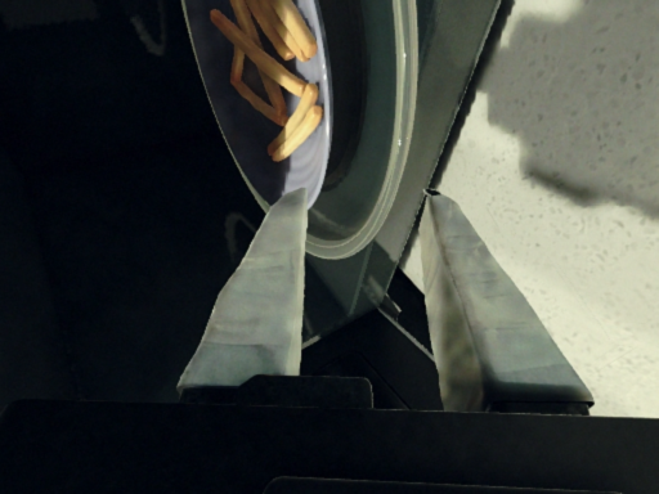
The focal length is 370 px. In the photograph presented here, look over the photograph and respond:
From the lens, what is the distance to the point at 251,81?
10.80 inches

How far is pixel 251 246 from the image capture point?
89mm

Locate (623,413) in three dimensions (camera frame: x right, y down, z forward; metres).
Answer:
(0.159, 0.090, 0.202)

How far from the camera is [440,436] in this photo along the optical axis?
4.7 cm

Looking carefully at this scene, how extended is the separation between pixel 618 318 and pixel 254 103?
253 millimetres

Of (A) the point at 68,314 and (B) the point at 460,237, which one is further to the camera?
(A) the point at 68,314

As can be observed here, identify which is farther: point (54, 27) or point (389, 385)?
point (54, 27)

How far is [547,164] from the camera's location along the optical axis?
18.5 cm

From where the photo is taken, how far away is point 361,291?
291 mm

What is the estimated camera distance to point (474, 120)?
211 mm

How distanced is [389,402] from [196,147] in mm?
349

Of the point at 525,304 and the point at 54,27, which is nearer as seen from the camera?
the point at 525,304

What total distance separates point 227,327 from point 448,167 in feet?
0.680

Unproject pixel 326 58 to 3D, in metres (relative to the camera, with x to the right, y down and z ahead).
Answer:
(-0.001, -0.080, 0.159)

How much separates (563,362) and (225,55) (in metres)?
0.305

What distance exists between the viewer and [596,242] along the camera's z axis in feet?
0.588

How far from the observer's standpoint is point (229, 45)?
0.281m

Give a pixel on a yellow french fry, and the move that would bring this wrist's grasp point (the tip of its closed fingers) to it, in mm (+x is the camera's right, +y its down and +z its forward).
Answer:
[294, 16], offset (-32, -101, 65)
